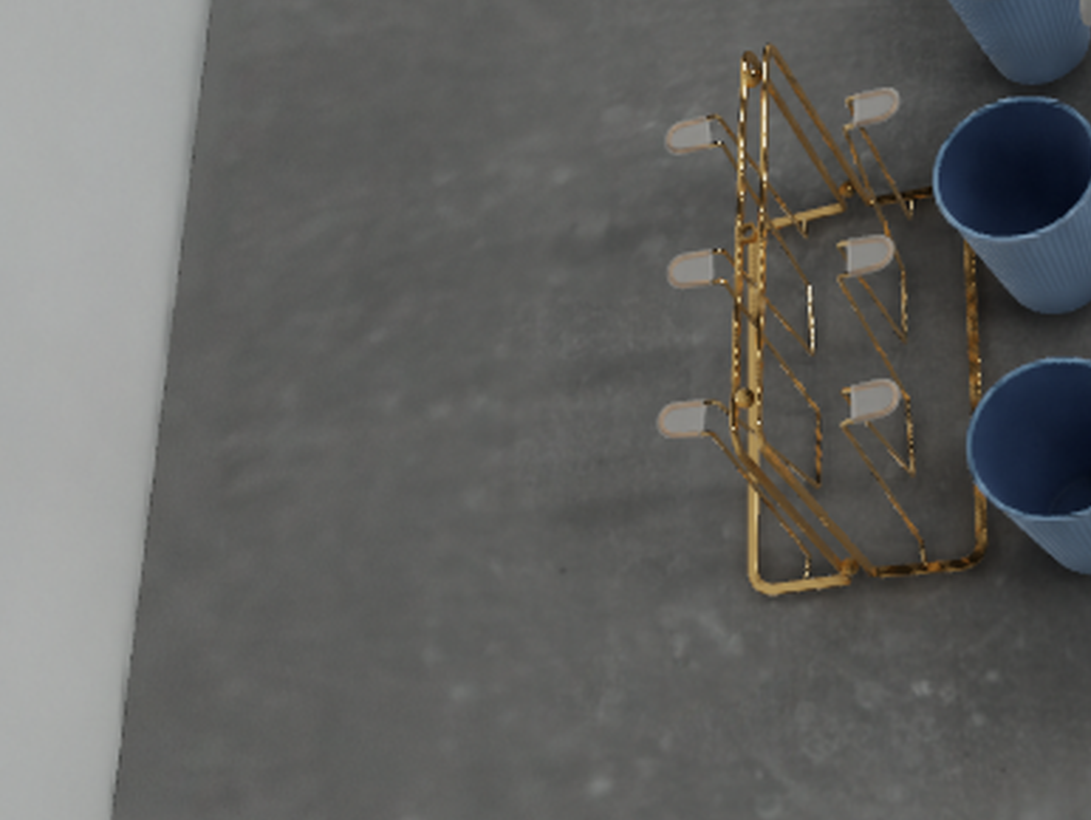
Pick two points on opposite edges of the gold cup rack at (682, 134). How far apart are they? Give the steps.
Physical size: about 27.8 cm
Edge pixels: (750, 50), (842, 585)
Size in pixels = sqrt((842 - 750)^2 + (585 - 50)^2) = 543 px
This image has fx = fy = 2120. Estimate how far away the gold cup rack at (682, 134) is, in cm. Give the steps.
Distance from the camera = focal length * physical size / size in pixels = 2120 * 27.8 / 543 = 108.5 cm
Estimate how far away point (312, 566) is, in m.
1.257
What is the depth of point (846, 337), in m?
1.181
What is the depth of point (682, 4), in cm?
133.2
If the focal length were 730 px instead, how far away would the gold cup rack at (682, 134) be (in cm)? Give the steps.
Distance from the camera = focal length * physical size / size in pixels = 730 * 27.8 / 543 = 37.4 cm
